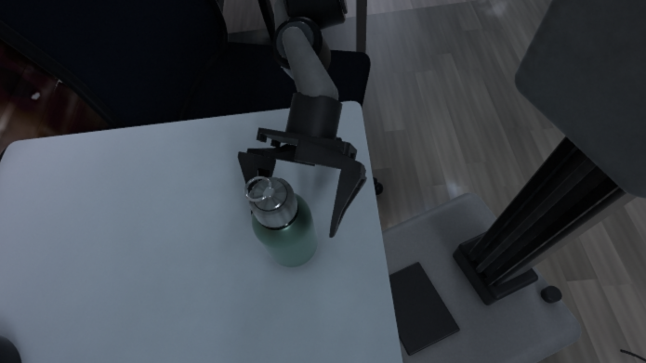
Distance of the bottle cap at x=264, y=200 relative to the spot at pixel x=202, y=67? 819 millimeters
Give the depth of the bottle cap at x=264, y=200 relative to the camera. 323 millimeters
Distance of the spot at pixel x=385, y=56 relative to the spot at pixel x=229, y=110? 1047 millimeters
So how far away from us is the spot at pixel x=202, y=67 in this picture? 1002 millimeters
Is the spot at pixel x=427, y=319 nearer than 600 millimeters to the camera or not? No
